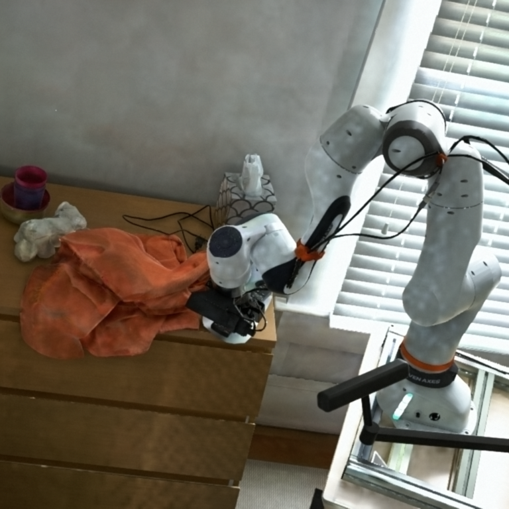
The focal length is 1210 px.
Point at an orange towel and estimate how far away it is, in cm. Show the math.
Pixel: (129, 283)
Endpoints: (111, 228), (118, 355)
Size in the image = √((118 - 111)² + (355 - 228)²) = 127 px
Real size ≈ 30.0 cm
Depth = focal length · real size / size in the image = 1210 · 30.0 / 127 = 285.8 cm
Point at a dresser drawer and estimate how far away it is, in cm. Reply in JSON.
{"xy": [138, 434], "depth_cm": 291.6}
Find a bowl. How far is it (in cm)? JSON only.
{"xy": [13, 214], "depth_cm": 284.3}
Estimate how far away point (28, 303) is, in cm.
264.5
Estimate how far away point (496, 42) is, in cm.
274.7
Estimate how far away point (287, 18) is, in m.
2.779
